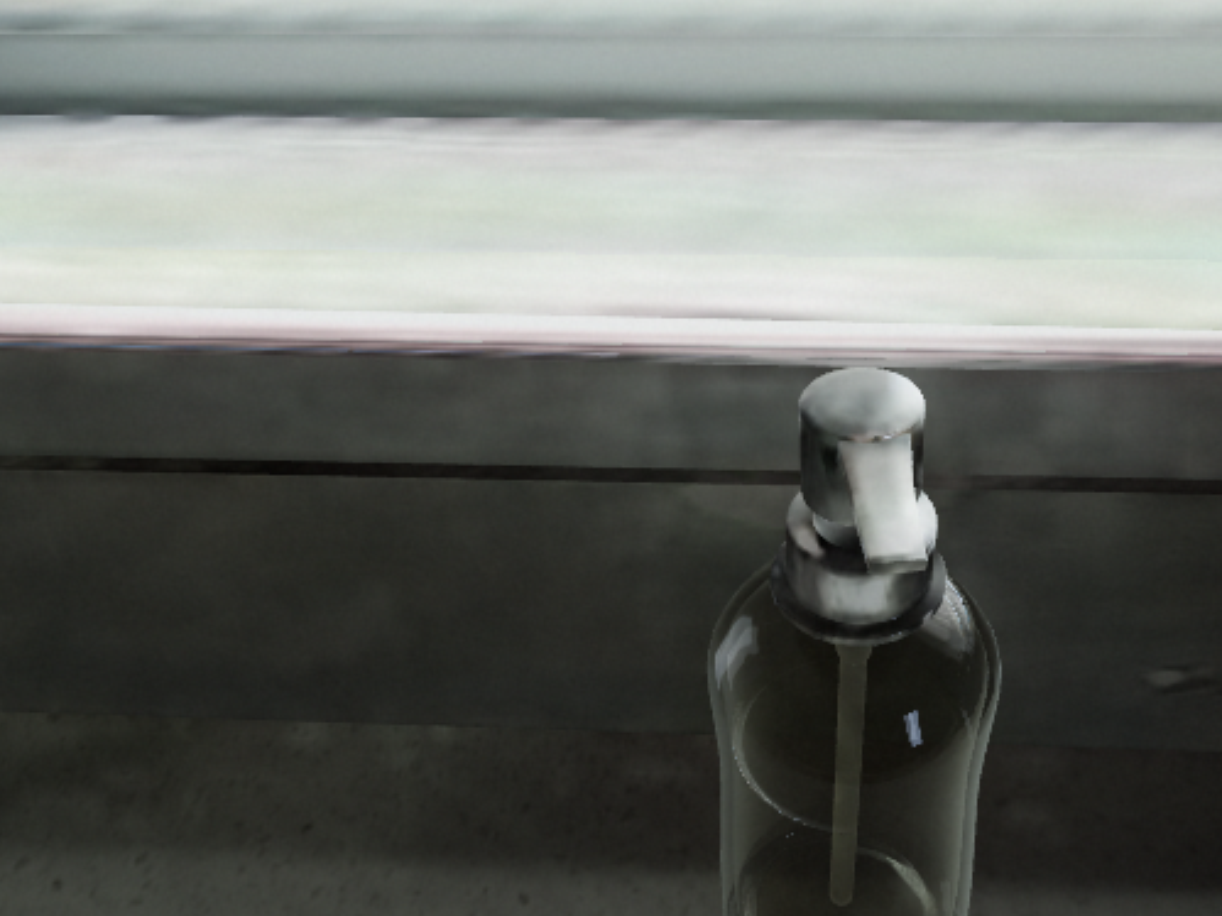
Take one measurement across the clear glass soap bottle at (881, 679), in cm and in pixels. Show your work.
Physical span ≈ 6.7 cm
Endpoints: (707, 679), (1000, 679)
Span in pixels = 1000 - 707 = 293 px
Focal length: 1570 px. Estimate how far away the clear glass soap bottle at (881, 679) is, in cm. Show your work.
Distance from the camera = focal length * physical span / span in pixels = 1570 * 6.7 / 293 = 35.9 cm
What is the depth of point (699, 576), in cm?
45.2
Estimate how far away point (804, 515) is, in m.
0.34
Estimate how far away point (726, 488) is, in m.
0.43
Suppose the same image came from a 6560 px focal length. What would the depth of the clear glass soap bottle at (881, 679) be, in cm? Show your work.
Distance from the camera = focal length * physical span / span in pixels = 6560 * 6.7 / 293 = 150.0 cm
